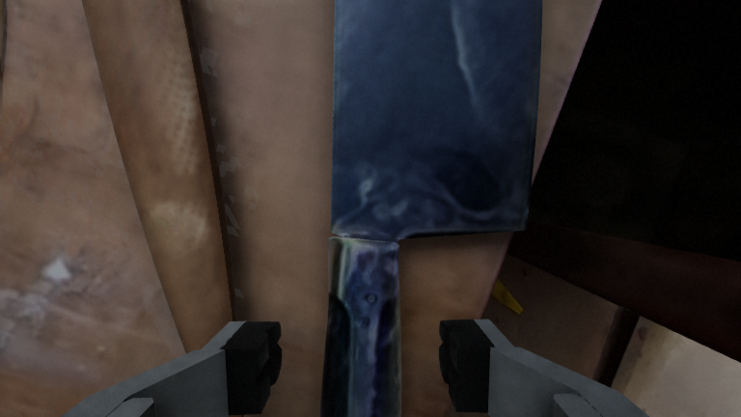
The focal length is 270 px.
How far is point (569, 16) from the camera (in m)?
0.105
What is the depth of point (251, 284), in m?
0.112
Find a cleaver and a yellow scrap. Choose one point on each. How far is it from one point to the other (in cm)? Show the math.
Cleaver: pixel (425, 124), depth ≈ 10.2 cm
Yellow scrap: pixel (502, 296), depth ≈ 91.5 cm
Offset in the image plane ≈ 53.2 cm
Depth offset = 91.5 - 10.2 = 81.3 cm
Distance = √(offset in the image plane² + depth offset²) = √(53.2² + 81.3²) = 97.2 cm
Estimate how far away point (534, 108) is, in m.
0.102
